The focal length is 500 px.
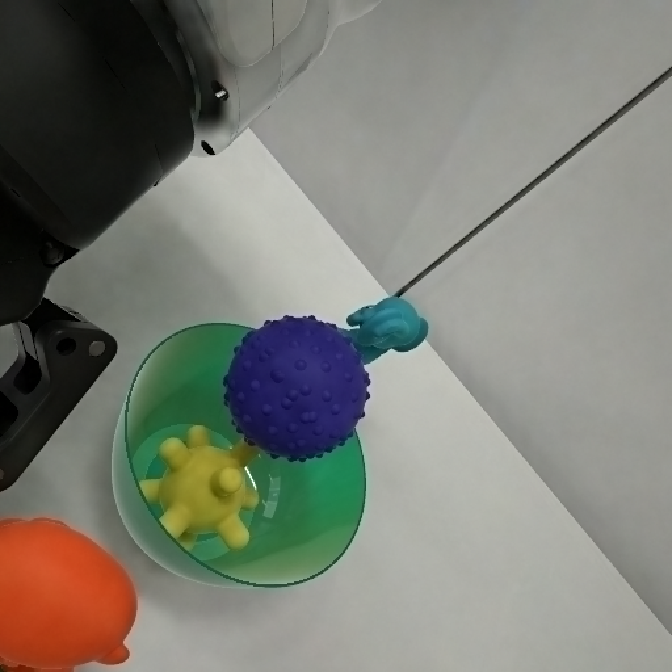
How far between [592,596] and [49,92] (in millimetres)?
683

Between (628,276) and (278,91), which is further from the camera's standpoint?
(628,276)

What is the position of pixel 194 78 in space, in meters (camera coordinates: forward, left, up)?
(0.137, 0.039, 0.071)

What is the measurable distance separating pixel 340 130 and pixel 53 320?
51.0 centimetres

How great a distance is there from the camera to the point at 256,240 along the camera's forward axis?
51.7 centimetres

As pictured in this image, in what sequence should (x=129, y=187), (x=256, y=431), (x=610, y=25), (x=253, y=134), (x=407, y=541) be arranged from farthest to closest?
1. (x=253, y=134)
2. (x=610, y=25)
3. (x=407, y=541)
4. (x=256, y=431)
5. (x=129, y=187)

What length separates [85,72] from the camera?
0.110 meters

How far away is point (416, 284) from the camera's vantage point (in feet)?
2.049

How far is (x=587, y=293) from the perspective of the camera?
1.778ft

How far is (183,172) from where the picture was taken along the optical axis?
0.497 metres

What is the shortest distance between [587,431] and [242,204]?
1.586ft

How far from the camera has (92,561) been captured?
14.3 centimetres

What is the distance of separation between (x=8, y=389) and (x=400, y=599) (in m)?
0.330

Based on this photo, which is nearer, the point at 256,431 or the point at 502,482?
the point at 256,431

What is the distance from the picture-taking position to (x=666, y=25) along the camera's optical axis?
434 mm

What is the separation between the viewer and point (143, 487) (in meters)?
0.282

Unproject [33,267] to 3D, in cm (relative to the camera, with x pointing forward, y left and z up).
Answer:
(14.0, 8.6, 1.9)
